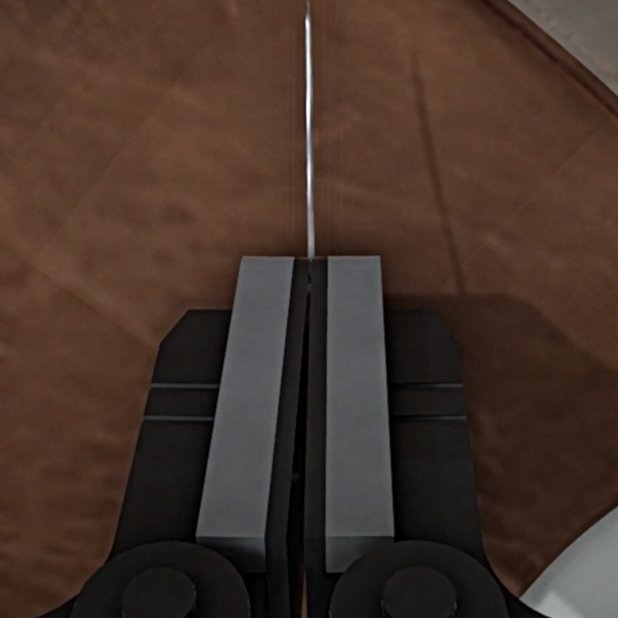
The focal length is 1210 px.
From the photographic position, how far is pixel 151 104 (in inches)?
4.88

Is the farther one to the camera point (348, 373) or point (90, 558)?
point (90, 558)

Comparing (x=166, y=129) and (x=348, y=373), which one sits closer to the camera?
(x=348, y=373)

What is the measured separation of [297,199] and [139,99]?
19 mm

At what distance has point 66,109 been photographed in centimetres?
12.4

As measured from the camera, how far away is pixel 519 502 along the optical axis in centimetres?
14.7

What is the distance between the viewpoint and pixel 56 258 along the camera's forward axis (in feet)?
0.425

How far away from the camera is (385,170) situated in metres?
0.127

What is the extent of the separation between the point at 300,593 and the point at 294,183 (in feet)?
0.140

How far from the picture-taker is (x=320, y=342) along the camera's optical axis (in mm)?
106

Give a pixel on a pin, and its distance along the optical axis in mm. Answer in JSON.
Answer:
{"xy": [306, 34], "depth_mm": 111}

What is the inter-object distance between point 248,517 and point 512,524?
2.56 inches

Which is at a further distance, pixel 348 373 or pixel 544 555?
pixel 544 555

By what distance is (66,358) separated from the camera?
0.441 feet

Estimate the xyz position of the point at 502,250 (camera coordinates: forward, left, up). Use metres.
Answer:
(0.131, -0.021, 0.006)

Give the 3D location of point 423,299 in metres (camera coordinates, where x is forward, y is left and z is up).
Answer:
(0.135, -0.013, 0.001)

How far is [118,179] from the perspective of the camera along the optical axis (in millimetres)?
127

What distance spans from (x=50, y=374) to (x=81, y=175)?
0.023m
